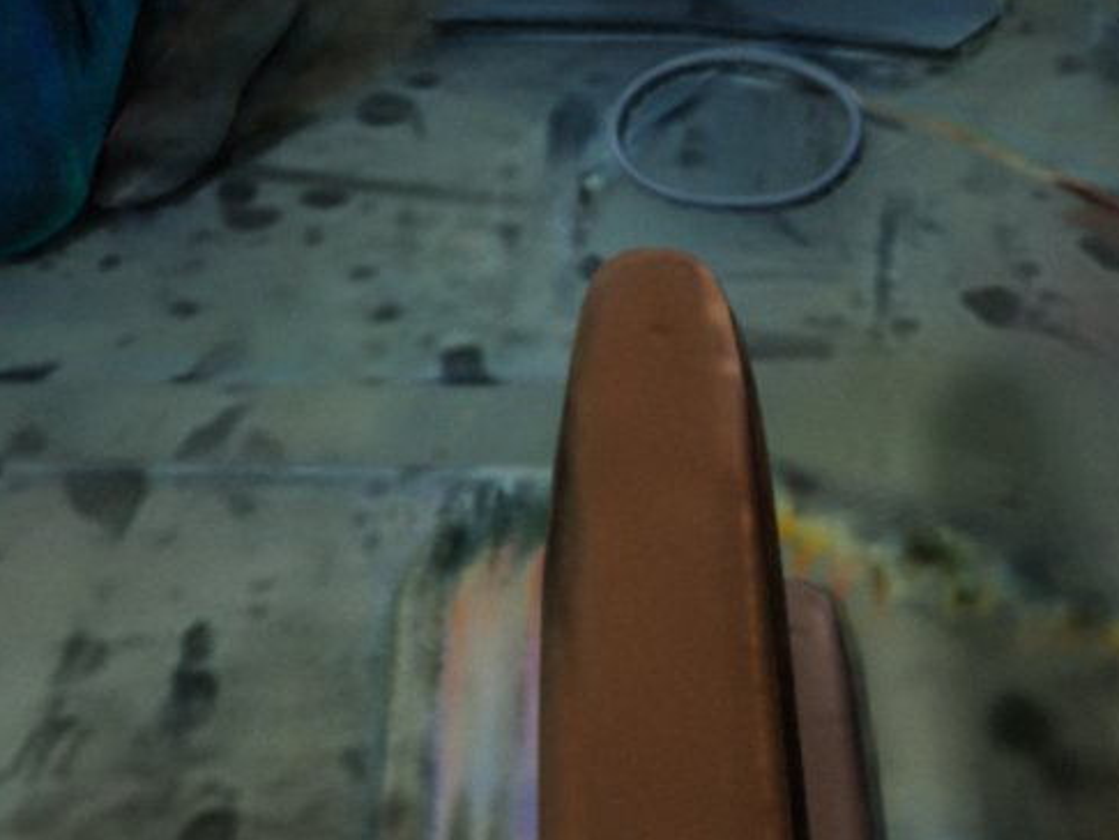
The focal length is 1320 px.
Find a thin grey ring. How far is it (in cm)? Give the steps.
Pixel: (781, 65)
Edges: (608, 130), (862, 130)
Size in the image = 862 − 608 = 254 px
Actual size ≈ 5.0 cm
Distance = focal length × actual size ÷ size in the image = 1320 × 5.0 ÷ 254 = 26.0 cm
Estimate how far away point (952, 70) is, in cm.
27.2
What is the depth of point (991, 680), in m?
0.190
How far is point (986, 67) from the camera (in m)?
0.272
